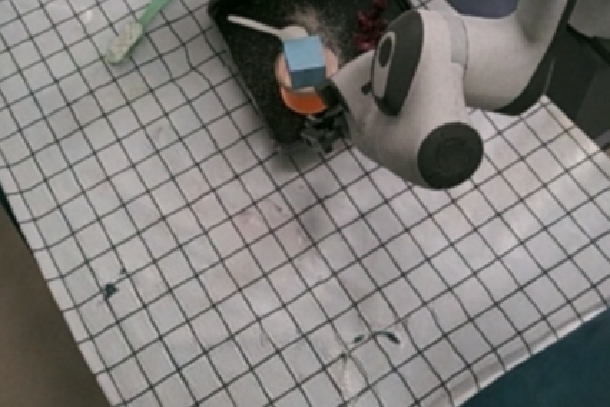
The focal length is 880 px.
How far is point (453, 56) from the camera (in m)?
0.87
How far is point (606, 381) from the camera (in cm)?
105.5
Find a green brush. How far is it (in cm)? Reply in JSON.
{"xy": [132, 39], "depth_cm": 133.9}
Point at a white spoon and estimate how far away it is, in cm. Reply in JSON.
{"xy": [295, 33], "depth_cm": 132.2}
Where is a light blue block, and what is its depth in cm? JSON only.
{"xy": [307, 69], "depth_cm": 116.6}
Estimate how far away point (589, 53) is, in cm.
128.6
